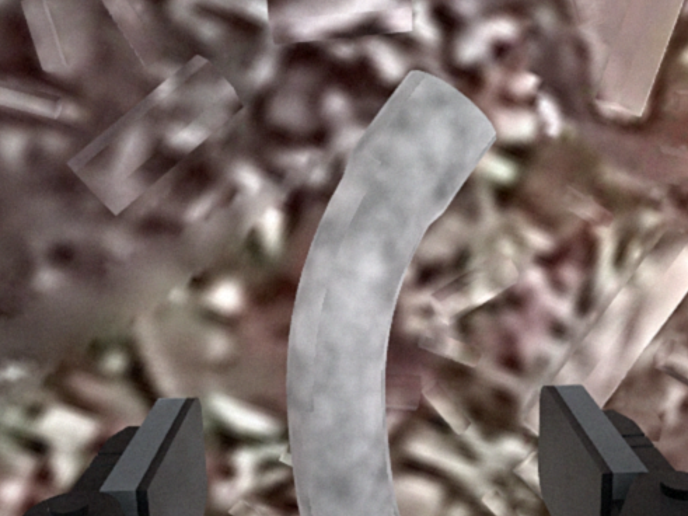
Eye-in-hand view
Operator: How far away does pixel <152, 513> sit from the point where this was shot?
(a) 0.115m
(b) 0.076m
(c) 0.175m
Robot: (a)
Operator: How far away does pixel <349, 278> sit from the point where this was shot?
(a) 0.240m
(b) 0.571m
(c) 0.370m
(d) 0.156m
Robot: (d)
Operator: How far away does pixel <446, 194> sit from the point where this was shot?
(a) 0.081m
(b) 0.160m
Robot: (b)
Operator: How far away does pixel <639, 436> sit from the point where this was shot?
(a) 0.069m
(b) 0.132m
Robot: (b)
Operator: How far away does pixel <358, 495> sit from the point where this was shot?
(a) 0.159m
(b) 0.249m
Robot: (a)
